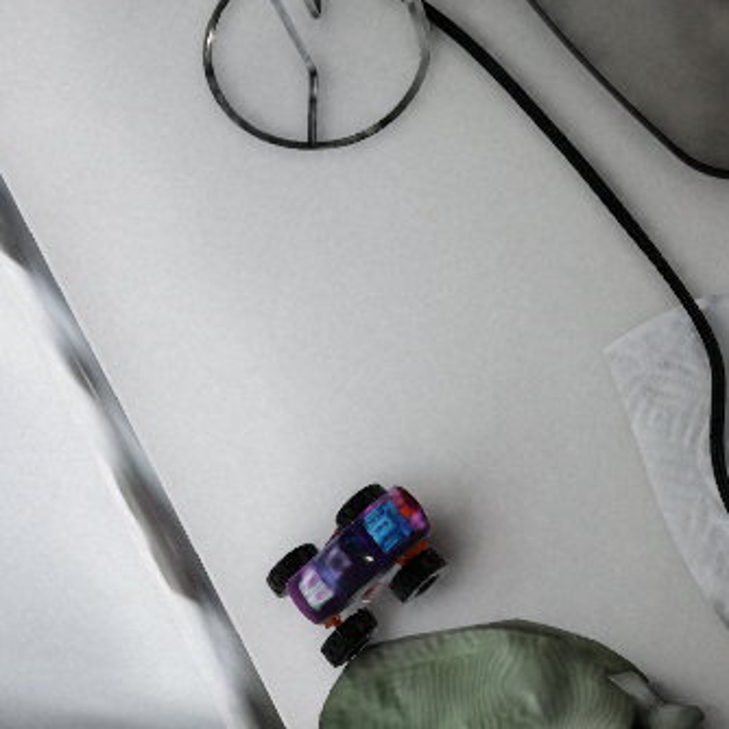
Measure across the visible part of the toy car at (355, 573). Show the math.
Actual size ≈ 6.7 cm
Endpoints: (306, 617), (425, 512)
Size in pixels = √((425 − 306)² + (617 − 512)²) = 159 px
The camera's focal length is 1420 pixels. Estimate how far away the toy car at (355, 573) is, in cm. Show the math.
Distance from the camera = focal length × actual size / size in pixels = 1420 × 6.7 / 159 = 59.8 cm
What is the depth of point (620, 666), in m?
0.635
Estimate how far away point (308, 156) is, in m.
0.743
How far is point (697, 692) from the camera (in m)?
0.633
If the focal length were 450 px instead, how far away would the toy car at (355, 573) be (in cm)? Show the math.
Distance from the camera = focal length × actual size / size in pixels = 450 × 6.7 / 159 = 19.0 cm
